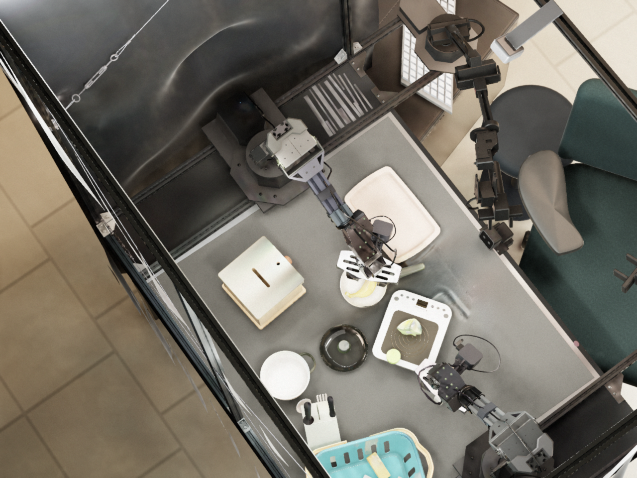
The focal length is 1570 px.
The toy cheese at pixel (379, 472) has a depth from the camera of 3.61 m.
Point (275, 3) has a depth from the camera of 3.44 m.
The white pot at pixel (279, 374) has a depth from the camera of 3.71 m.
